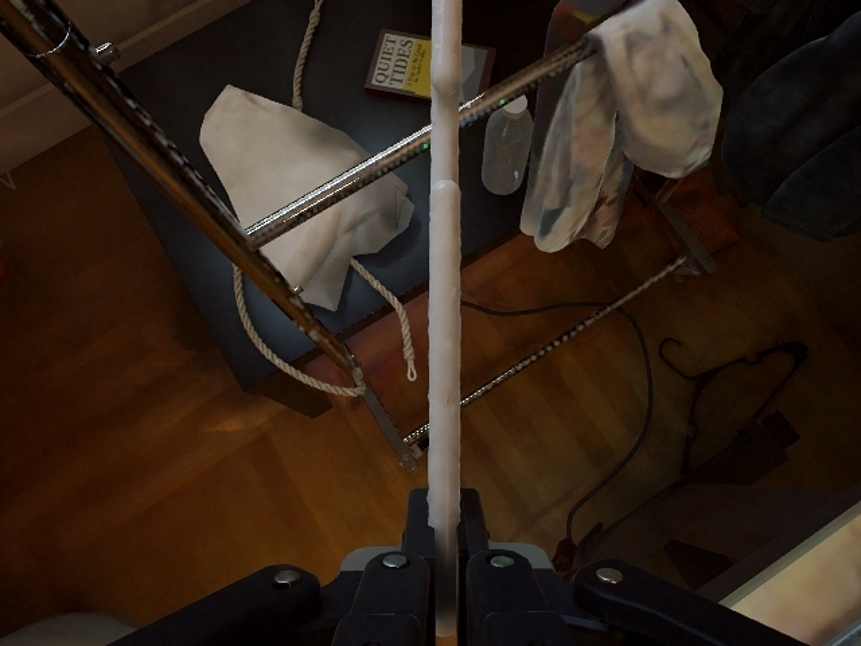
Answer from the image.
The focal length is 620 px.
gripper lateral delta to the clothes rack seen at <55, 47>	Left by 150 millimetres
Image-frame vertical shift to point the fingers at the clothes rack seen at <55, 47>	Up
end effector to the clothes rack seen at <55, 47> axial	102 millimetres
